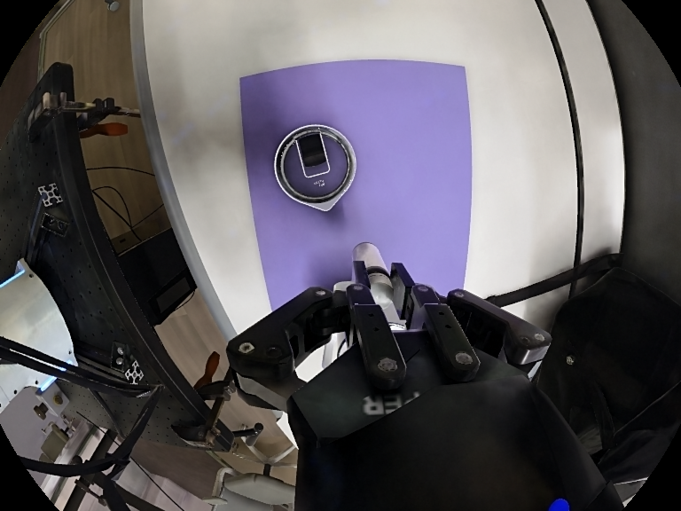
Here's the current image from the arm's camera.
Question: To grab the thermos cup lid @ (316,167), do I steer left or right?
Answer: left

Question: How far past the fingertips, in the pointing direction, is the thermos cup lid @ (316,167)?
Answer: 5.0 inches

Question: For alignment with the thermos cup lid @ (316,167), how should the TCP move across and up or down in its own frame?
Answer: 1.8 inches left, 2.7 inches up

